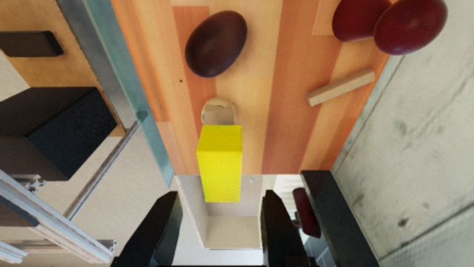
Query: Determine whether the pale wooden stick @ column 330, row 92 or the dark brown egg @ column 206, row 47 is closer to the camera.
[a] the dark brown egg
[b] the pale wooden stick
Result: a
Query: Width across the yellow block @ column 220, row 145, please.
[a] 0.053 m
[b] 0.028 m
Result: b
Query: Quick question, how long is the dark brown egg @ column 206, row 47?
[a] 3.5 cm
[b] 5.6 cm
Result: b
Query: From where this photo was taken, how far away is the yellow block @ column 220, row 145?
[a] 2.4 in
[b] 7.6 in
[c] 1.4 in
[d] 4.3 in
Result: d
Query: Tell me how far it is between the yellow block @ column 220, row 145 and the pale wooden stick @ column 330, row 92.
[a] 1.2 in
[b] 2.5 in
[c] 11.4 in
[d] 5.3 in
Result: d
